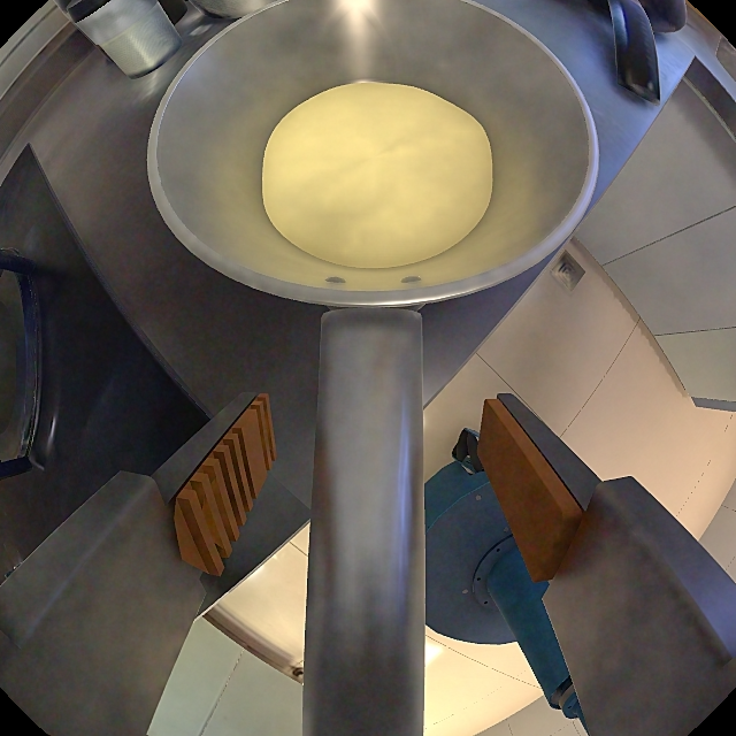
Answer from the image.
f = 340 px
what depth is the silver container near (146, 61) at approximately 15.1 centimetres
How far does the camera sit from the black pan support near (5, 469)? approximately 13.5 centimetres
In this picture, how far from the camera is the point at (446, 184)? approximately 14.5 centimetres
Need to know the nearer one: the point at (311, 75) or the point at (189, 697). the point at (311, 75)
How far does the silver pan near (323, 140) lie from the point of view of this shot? approximately 14.8 centimetres
